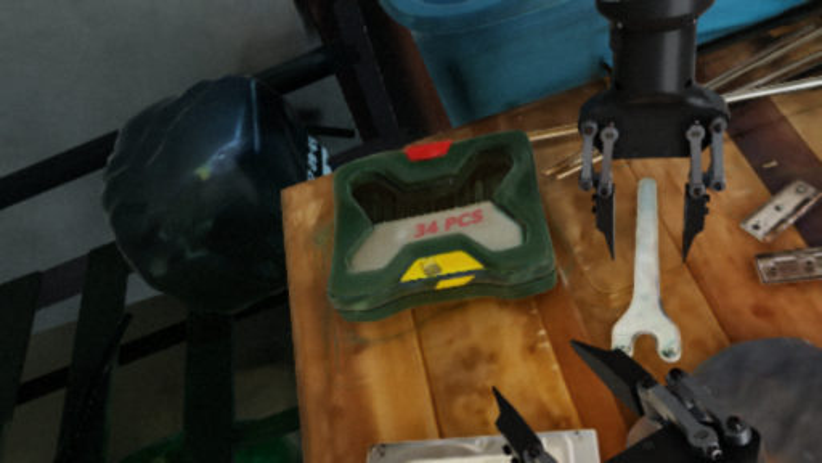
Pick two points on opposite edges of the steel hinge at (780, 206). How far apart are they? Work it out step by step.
True span ≈ 2.6 cm
Endpoints: (772, 196), (792, 223)
Span in pixels = √((792 − 772)² + (223 − 196)²) = 34 px
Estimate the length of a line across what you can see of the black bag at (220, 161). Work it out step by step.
True span ≈ 35.5 cm
Endpoints: (170, 295), (253, 77)
Span in pixels = √((253 − 170)² + (295 − 77)²) = 233 px
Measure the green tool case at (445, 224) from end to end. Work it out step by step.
True span ≈ 16.7 cm
Endpoints: (334, 242), (542, 210)
Span in pixels = √((542 − 334)² + (242 − 210)²) = 210 px
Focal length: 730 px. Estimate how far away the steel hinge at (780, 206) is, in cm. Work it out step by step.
Depth = focal length × true span / span in pixels = 730 × 2.6 / 34 = 55.8 cm
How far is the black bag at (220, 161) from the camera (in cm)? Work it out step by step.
Depth = focal length × true span / span in pixels = 730 × 35.5 / 233 = 111.2 cm
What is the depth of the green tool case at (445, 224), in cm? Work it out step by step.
Depth = focal length × true span / span in pixels = 730 × 16.7 / 210 = 58.1 cm
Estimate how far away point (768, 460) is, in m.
0.42
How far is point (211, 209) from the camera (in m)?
1.00
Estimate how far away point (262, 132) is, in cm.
105.5
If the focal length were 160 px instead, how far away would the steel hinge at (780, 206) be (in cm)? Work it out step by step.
Depth = focal length × true span / span in pixels = 160 × 2.6 / 34 = 12.2 cm
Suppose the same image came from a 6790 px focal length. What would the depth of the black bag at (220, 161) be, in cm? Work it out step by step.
Depth = focal length × true span / span in pixels = 6790 × 35.5 / 233 = 1034.5 cm
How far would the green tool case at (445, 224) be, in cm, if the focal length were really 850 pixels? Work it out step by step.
Depth = focal length × true span / span in pixels = 850 × 16.7 / 210 = 67.6 cm
